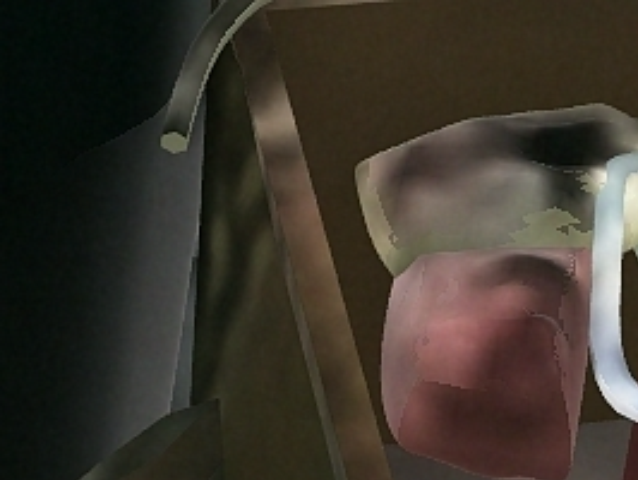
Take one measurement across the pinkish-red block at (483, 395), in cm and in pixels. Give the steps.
Real size ≈ 3.4 cm
Endpoints: (481, 474), (488, 249)
Apparent size = √((488 − 481)² + (474 − 249)²) = 225 px
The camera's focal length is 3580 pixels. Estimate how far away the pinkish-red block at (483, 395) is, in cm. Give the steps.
Depth = focal length × real size ÷ apparent size = 3580 × 3.4 ÷ 225 = 54.1 cm
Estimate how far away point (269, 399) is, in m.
0.514
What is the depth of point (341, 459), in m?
0.482
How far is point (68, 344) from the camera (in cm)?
62.7
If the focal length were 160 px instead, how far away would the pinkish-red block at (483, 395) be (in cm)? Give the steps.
Depth = focal length × real size ÷ apparent size = 160 × 3.4 ÷ 225 = 2.4 cm
